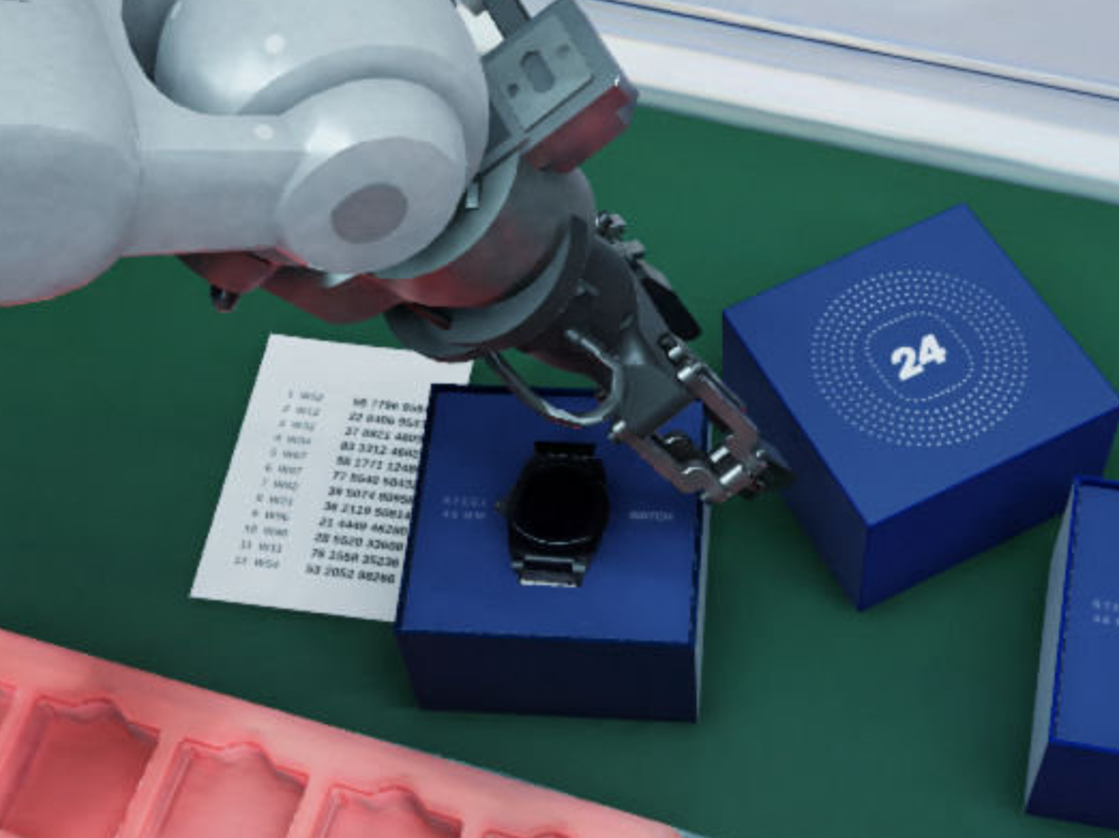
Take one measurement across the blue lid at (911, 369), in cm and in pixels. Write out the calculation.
Actual span ≈ 14.5 cm
Edge pixels: (853, 251), (999, 544)
Span in the image = √((999 - 853)² + (544 - 251)²) = 327 px
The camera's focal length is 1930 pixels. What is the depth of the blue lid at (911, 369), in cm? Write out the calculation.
Depth = focal length · actual span / span in the image = 1930 · 14.5 / 327 = 85.6 cm
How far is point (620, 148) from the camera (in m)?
1.001
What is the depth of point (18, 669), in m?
0.822
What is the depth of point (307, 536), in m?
0.883
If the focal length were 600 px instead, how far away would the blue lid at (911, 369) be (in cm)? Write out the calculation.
Depth = focal length · actual span / span in the image = 600 · 14.5 / 327 = 26.6 cm
